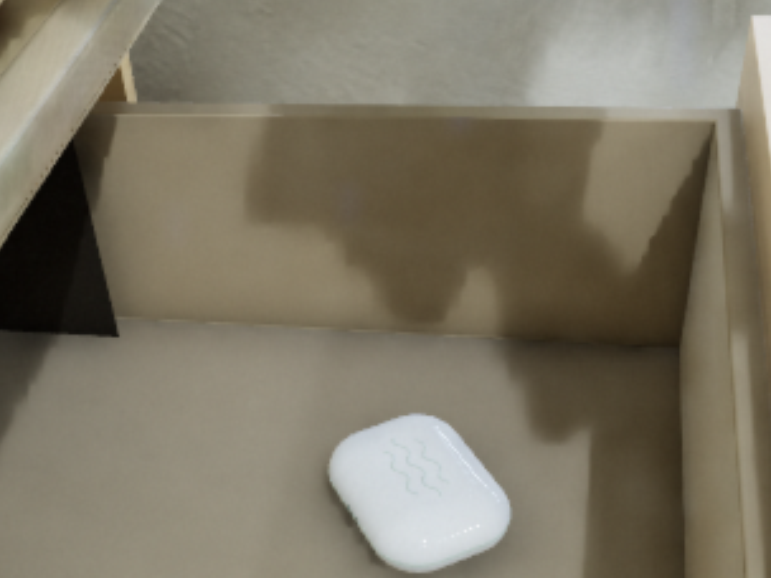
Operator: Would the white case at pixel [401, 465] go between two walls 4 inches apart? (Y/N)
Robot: Y
